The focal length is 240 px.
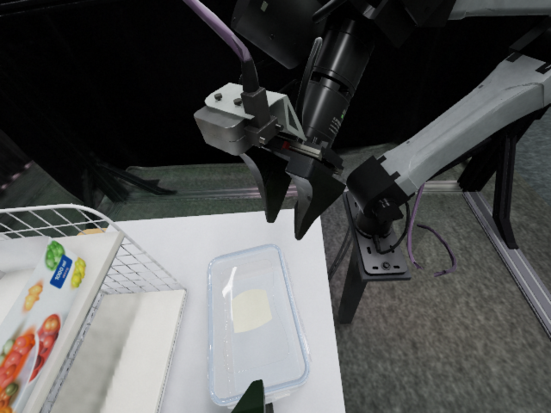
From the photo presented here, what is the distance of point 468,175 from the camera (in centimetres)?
118.1

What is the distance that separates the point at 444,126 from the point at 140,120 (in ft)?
4.694

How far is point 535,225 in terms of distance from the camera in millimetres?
1081

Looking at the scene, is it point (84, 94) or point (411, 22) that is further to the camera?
point (84, 94)

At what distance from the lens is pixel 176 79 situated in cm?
116.4

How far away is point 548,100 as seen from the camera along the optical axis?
0.281 metres

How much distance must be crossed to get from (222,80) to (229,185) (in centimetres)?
60.8

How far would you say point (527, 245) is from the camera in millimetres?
1027

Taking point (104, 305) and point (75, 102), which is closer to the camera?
point (104, 305)

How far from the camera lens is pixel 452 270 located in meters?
0.363

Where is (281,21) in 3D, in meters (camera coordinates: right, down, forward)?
(0.004, -0.137, 0.175)

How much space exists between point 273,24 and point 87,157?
4.922ft

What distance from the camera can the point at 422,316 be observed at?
904 millimetres

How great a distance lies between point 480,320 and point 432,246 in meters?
0.317

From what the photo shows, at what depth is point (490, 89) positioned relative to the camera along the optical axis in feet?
0.961

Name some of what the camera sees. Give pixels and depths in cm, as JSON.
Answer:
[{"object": "shelf board", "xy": [118, 329], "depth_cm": 39.2}]

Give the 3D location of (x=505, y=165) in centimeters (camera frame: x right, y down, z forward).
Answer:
(95.6, -17.0, 98.8)

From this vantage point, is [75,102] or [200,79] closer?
[200,79]
